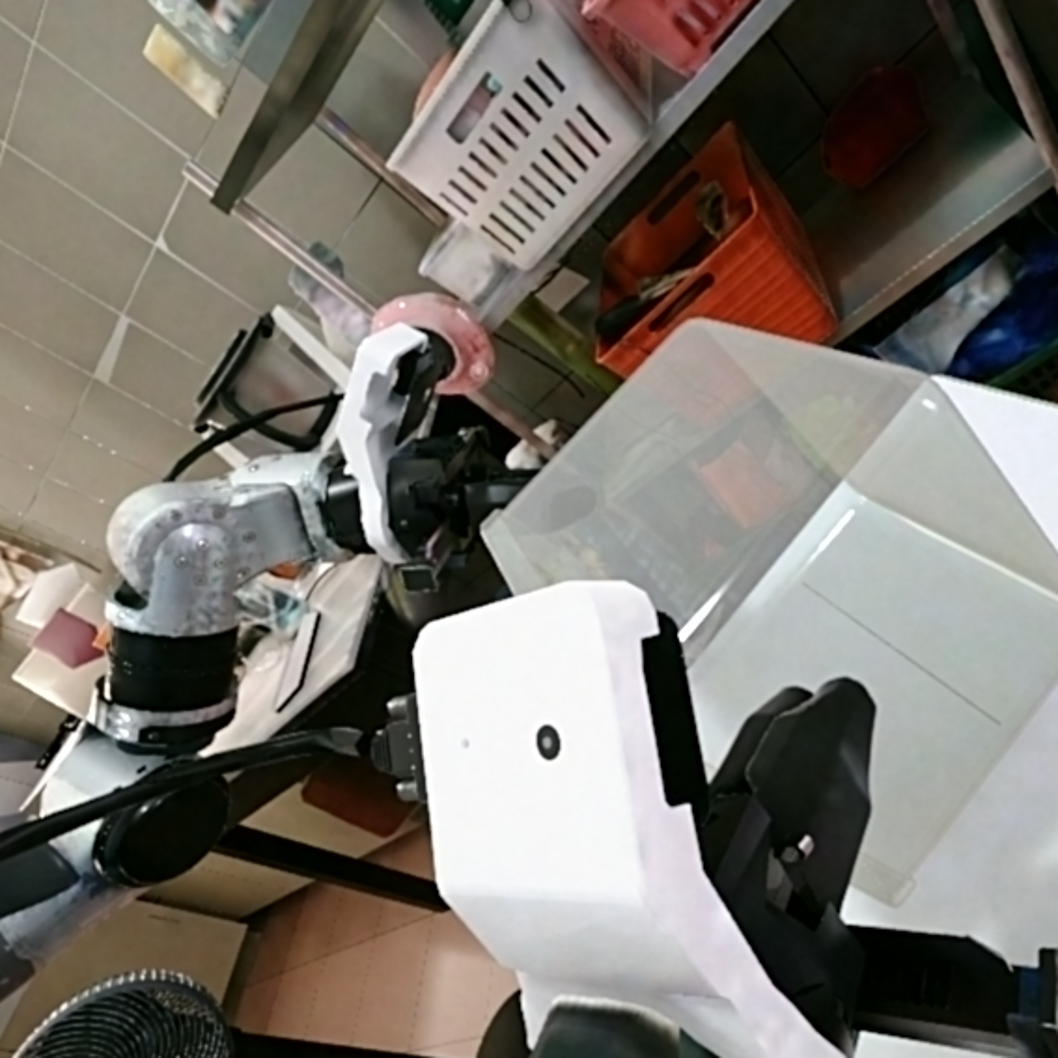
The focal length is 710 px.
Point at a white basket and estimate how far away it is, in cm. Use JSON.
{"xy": [592, 64], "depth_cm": 72.0}
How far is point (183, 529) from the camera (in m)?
0.337
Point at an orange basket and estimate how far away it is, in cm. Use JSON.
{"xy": [719, 269], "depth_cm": 89.6}
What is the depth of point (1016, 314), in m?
0.981
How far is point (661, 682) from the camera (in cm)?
12.8
